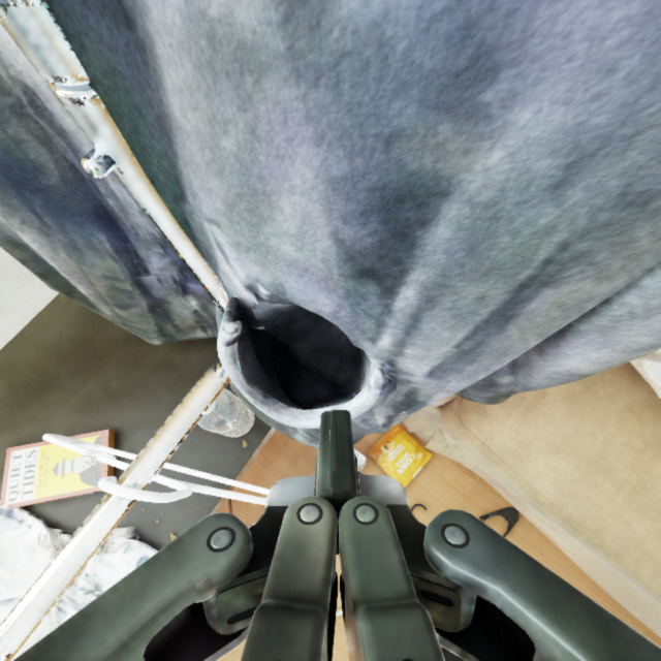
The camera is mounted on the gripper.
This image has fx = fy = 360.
1. How far does the clothes rack at (58,68) lie from the point of view of this shot (millimetres)? Tell me briefly.
The depth is 95 mm.
2. Give me the range from the camera to point (87,147). In millimetres, please. Tell me briefly.
It's about 260 mm away.
3. Could you work out the distance between the clothes rack at (58,68) and point (477,479) (millimetres)? Tell me briefly.
Straight line: 1216 mm.
4. what depth is point (304,603) at
In millimetres, please. Tell me briefly.
Maybe 63 mm.
5. Nearer to camera: point (34,54), or point (477,479)? Tell me briefly.
That would be point (34,54).
6. how far away is point (358,322) from the camera in this shot
In millimetres, please. Tell me briefly.
Point (358,322) sits about 132 mm away.
7. Checking: how far is point (557,280) from my camera right now (millimetres)? Tell me briefly.
Looks like 92 mm.
